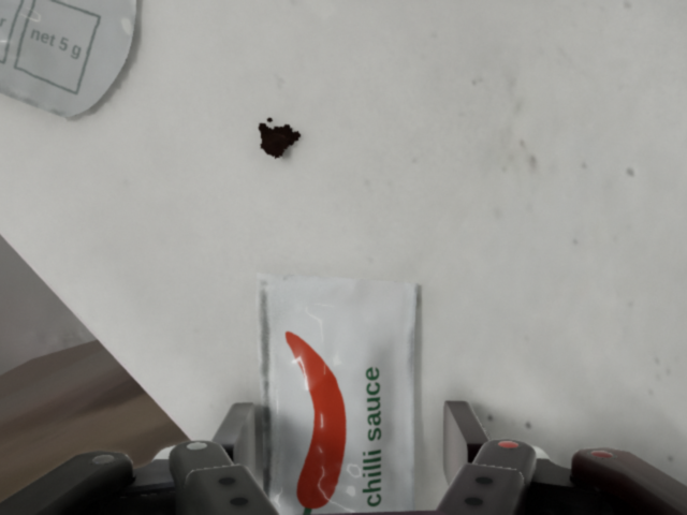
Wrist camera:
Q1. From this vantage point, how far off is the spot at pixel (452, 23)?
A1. around 191 mm

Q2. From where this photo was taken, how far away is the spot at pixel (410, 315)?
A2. around 195 mm

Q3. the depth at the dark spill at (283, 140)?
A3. around 192 mm

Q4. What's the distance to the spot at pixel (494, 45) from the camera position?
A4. around 191 mm

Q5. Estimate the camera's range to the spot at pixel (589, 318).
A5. around 198 mm

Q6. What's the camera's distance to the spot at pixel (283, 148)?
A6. around 192 mm

